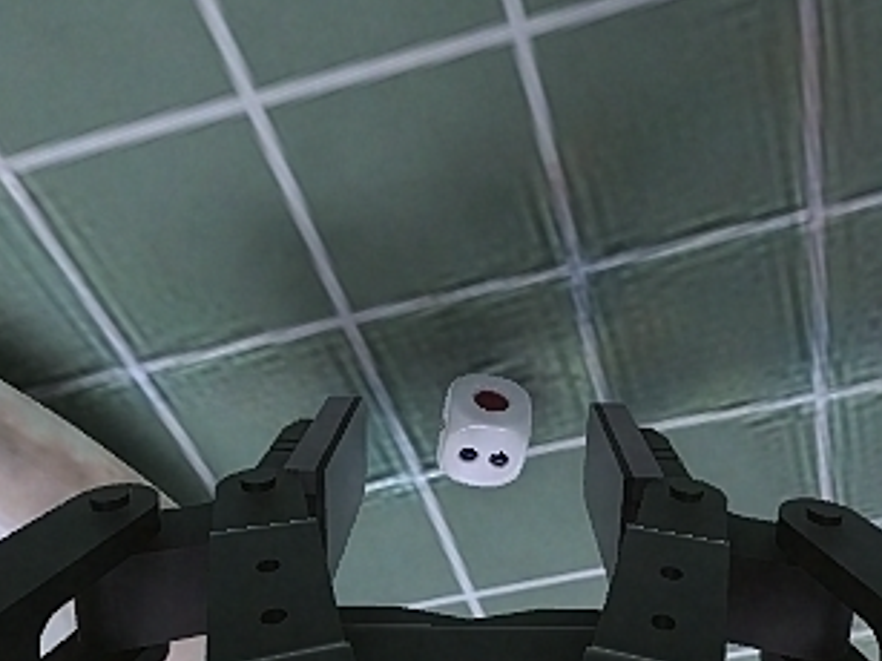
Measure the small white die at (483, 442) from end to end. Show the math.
True size ≈ 2.3 cm
Endpoints: (476, 485), (494, 376)
Size in pixels = √((494 - 476)² + (485 - 376)²) = 110 px
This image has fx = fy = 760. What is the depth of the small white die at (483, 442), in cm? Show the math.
Distance from the camera = focal length · true size / size in pixels = 760 · 2.3 / 110 = 15.9 cm
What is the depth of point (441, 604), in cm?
21.0
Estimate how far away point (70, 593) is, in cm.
8.9
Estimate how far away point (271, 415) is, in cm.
17.2
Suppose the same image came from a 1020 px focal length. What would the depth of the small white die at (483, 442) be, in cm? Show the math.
Distance from the camera = focal length · true size / size in pixels = 1020 · 2.3 / 110 = 21.3 cm
